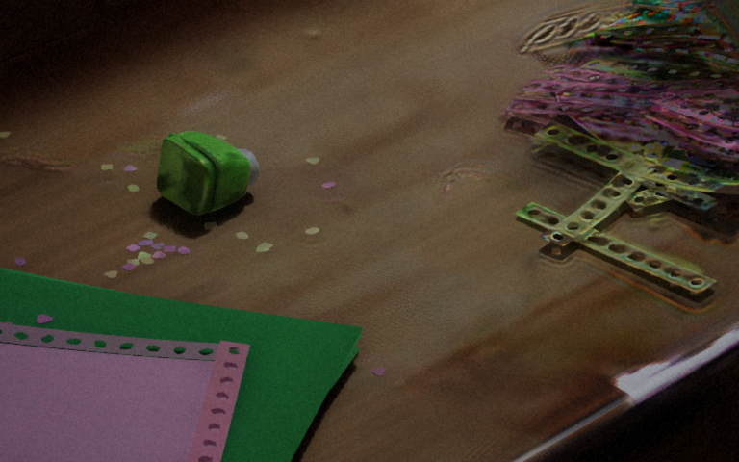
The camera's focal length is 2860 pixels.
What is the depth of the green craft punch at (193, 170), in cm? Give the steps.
Actual size ~ 3.8 cm
Endpoints: (159, 156), (246, 193)
Size in the image = sqrt((246 - 159)**2 + (193 - 156)**2) = 95 px
Distance = focal length * actual size / size in the image = 2860 * 3.8 / 95 = 114.4 cm
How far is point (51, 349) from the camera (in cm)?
104.7
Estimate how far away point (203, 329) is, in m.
1.064
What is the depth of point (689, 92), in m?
1.184
